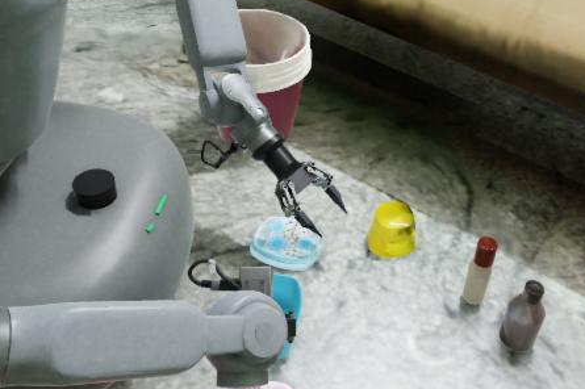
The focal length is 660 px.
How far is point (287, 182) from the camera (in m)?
1.209
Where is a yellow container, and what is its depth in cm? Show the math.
Location: (397, 229)
Edges: (391, 201), (391, 257)
Span in the image = 257 - 201 = 56 px
True span ~ 11.3 cm
Depth = focal length * true span / span in the image = 660 * 11.3 / 56 = 133.2 cm
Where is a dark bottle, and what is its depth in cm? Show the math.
Location: (523, 317)
Edges: (503, 316), (538, 330)
Span in the image = sqrt((538 - 503)**2 + (330 - 316)**2) = 38 px
True span ~ 6.4 cm
Depth = focal length * true span / span in the image = 660 * 6.4 / 38 = 111.2 cm
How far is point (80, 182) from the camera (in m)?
1.004
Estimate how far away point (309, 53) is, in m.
1.504
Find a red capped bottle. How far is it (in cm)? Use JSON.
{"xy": [479, 280], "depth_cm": 121.7}
